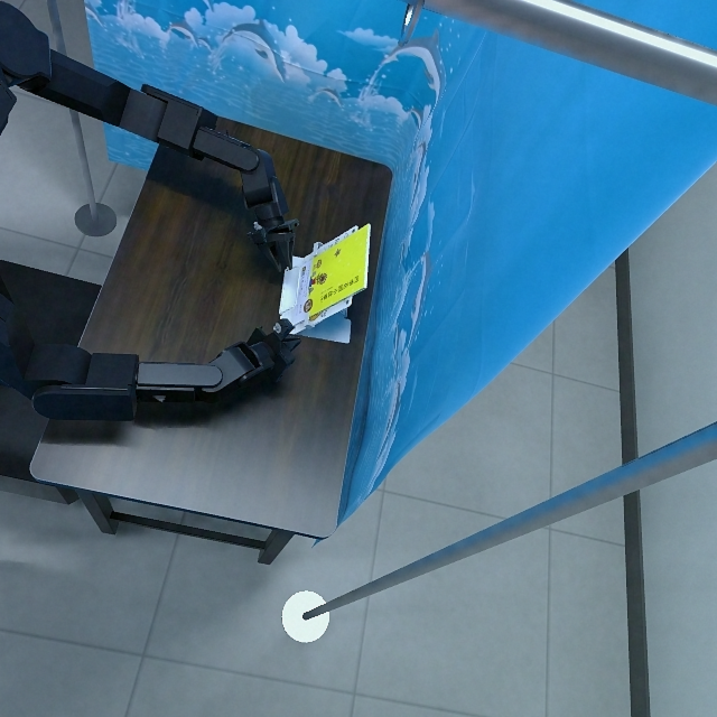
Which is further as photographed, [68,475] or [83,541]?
[83,541]

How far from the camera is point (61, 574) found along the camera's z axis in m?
1.79

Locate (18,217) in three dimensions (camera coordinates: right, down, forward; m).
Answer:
(-1.180, -0.488, 2.224)

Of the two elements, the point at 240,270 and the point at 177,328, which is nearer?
the point at 177,328

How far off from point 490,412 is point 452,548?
1562mm

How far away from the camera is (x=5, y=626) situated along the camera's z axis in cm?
170.8

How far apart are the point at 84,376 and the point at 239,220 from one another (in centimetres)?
58.3

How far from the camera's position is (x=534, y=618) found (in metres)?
2.05

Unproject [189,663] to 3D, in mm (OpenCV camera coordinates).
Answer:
(-467, 845, 1773)

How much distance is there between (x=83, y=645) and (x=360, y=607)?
2.551 feet

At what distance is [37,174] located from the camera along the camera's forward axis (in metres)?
2.32

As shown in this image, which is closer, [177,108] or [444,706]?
[177,108]

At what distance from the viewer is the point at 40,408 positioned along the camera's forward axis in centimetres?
111.2

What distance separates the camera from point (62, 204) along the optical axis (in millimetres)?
2287

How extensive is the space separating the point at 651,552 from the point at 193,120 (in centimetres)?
190.0

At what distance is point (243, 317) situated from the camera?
4.709 ft

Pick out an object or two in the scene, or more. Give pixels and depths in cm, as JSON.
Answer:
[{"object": "yellow book", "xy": [316, 290], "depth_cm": 142.3}, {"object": "book stand", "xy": [331, 319], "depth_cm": 148.5}]

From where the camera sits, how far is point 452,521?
212.7 centimetres
